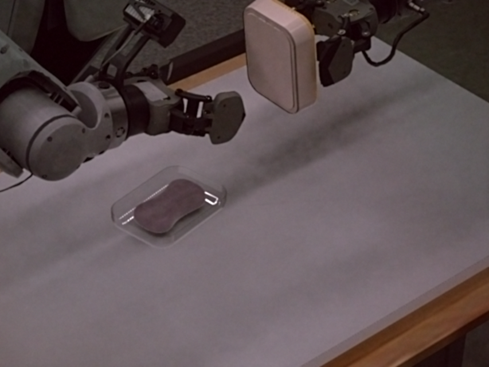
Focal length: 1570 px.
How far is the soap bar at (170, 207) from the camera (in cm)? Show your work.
True size ≈ 3.9 cm
Edge pixels: (160, 193), (179, 218)
Size in the image = √((179 − 160)² + (218 − 193)²) = 31 px
Distance = focal length × true size ÷ size in the image = 1570 × 3.9 ÷ 31 = 197.5 cm
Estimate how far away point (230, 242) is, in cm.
186.1
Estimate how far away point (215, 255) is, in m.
1.84
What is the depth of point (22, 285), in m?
1.79
